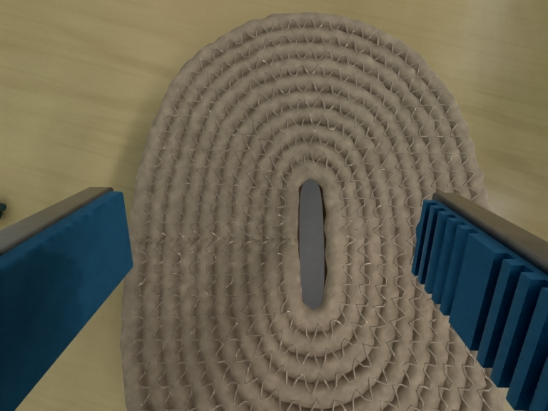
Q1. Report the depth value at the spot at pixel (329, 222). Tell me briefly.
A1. Approximately 5.5 inches.

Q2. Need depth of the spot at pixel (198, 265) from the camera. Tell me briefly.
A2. Roughly 5.3 inches from the viewpoint.

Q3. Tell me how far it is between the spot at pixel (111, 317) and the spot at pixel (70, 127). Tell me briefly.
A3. Somewhere around 5.6 inches.

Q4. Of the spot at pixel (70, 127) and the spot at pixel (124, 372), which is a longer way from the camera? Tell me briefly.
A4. The spot at pixel (70, 127), I'd say.

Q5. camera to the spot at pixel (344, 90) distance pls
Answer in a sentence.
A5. The depth is 6.1 inches.

